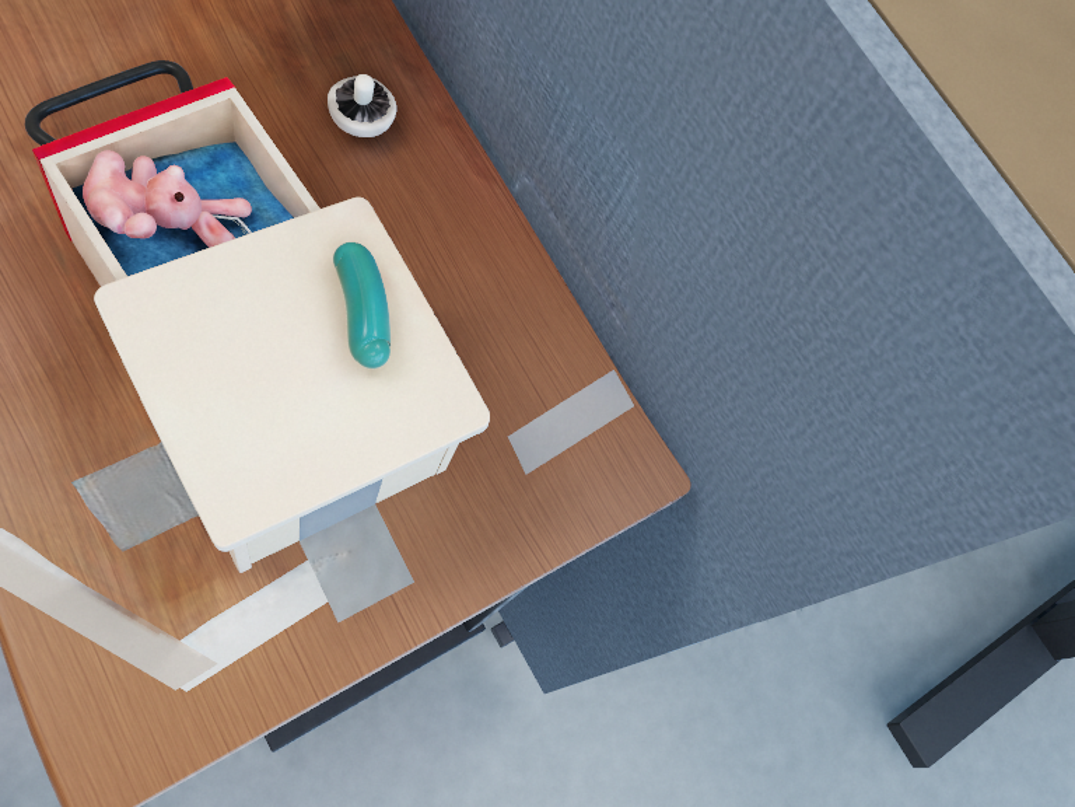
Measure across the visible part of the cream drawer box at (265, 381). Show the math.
Actual size ≈ 15.2 cm
Opposite edges: (158, 436), (426, 301)
Size in pixels = √((426 − 158)² + (436 − 301)²) = 300 px
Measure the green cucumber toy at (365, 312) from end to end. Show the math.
Actual size ≈ 6.9 cm
Opposite edges: (353, 242), (375, 368)
Size in pixels = √((375 − 353)² + (368 − 242)²) = 128 px
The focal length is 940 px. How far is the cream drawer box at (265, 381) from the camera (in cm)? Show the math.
Depth = focal length × actual size ÷ size in pixels = 940 × 15.2 ÷ 300 = 47.6 cm
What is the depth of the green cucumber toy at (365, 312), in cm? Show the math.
Depth = focal length × actual size ÷ size in pixels = 940 × 6.9 ÷ 128 = 50.7 cm
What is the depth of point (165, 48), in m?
0.64
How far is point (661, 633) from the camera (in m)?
0.78
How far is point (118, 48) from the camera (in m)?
0.64
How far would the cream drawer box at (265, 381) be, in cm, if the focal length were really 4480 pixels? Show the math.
Depth = focal length × actual size ÷ size in pixels = 4480 × 15.2 ÷ 300 = 227.0 cm
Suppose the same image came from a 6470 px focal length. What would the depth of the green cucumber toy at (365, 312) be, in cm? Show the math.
Depth = focal length × actual size ÷ size in pixels = 6470 × 6.9 ÷ 128 = 348.8 cm
